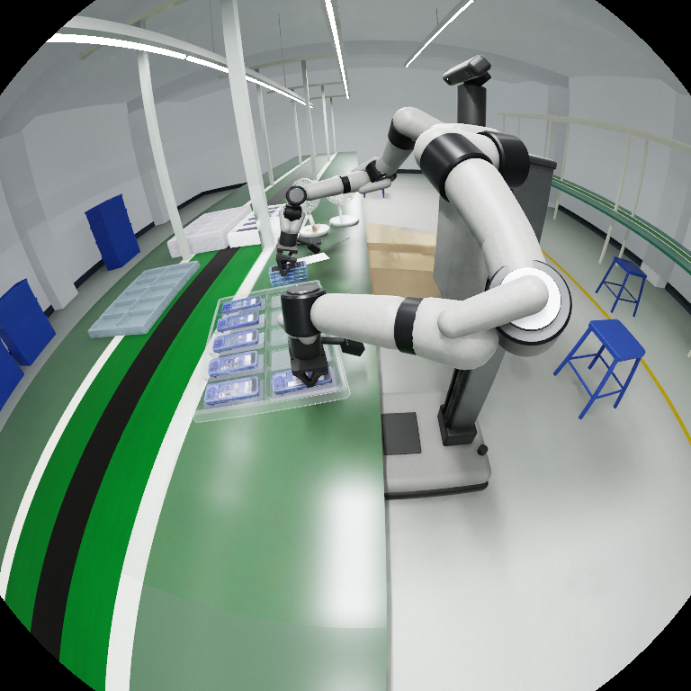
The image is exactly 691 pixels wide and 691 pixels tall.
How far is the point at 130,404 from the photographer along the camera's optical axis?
607 millimetres

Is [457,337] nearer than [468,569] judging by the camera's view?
Yes

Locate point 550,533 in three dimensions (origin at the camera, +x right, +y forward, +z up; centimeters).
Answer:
(88.7, 87.1, -81.3)

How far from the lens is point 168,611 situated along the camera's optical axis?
27.1 centimetres

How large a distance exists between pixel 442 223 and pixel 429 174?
30.5 cm

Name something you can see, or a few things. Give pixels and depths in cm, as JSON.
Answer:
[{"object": "grey post", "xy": [240, 114], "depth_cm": 83.2}, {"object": "blue phone", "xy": [225, 394], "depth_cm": 61.1}]

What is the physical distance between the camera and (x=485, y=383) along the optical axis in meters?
0.868

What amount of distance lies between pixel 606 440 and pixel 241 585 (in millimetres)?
1822

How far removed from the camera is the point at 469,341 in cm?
25.6

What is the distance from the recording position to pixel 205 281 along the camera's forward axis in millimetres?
1067

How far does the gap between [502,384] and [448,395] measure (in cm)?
72.7

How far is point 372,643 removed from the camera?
10.08 inches

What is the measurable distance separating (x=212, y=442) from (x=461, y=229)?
2.144 feet

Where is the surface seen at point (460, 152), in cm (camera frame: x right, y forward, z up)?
(14.0, 28.7, 23.6)

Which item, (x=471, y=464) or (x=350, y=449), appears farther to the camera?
(x=471, y=464)

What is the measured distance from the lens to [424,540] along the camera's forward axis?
0.966 m

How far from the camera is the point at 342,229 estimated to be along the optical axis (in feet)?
4.449
